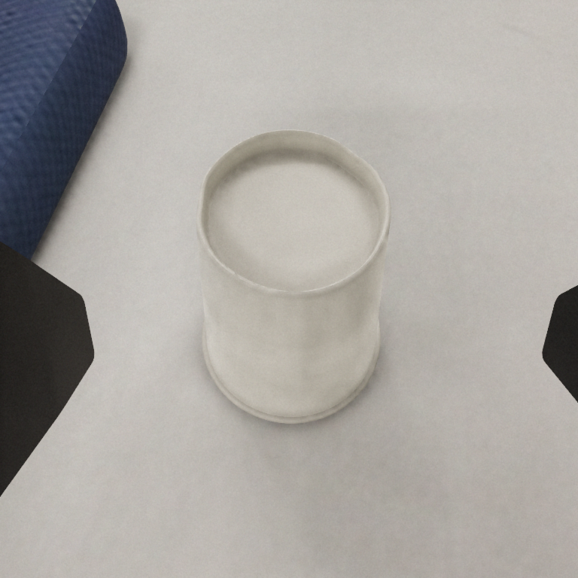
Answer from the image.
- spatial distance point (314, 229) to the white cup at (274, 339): 0.034 m
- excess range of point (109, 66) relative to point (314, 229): 0.129 m
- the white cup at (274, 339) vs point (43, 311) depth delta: 0.078 m
